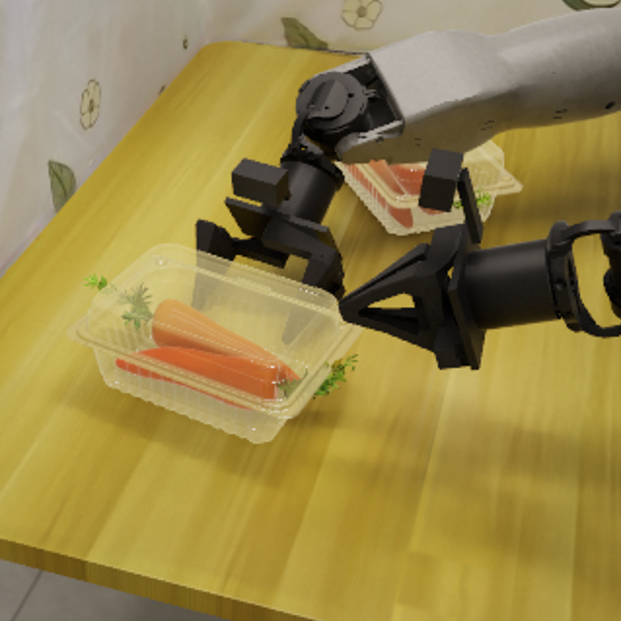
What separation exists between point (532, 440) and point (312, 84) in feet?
1.24

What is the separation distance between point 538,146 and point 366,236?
1.012ft

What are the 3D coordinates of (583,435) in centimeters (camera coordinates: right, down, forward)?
(21.6, 10.0, 89.9)

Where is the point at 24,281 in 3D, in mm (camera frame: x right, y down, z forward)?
(-273, -28, 1023)

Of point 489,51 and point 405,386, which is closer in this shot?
point 405,386

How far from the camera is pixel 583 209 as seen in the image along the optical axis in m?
1.21

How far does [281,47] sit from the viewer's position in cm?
153.9

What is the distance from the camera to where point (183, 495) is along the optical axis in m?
0.81

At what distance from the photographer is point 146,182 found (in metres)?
1.20

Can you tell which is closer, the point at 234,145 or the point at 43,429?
the point at 43,429

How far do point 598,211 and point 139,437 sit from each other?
59.9 centimetres

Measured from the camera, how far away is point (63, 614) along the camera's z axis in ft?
5.29

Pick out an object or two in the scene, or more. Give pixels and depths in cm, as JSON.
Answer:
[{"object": "clear plastic box", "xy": [168, 312], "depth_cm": 86.1}]

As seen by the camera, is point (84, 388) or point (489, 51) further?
point (489, 51)

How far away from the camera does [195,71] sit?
1.46m

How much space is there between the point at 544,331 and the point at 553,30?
0.29m

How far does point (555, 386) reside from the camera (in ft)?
3.11

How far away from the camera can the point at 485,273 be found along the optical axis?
760 millimetres
